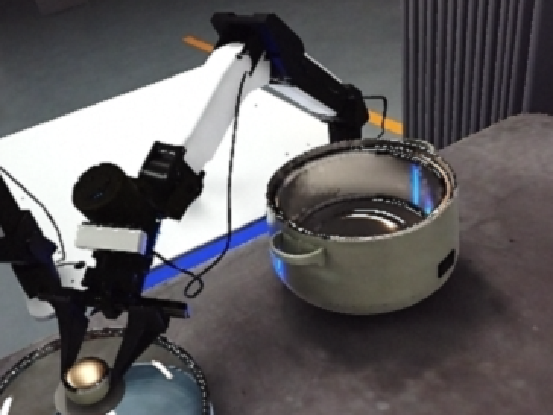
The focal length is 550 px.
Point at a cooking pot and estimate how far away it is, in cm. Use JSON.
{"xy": [383, 227], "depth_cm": 77.0}
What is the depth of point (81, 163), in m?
1.203
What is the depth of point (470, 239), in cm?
78.7
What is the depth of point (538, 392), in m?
0.574
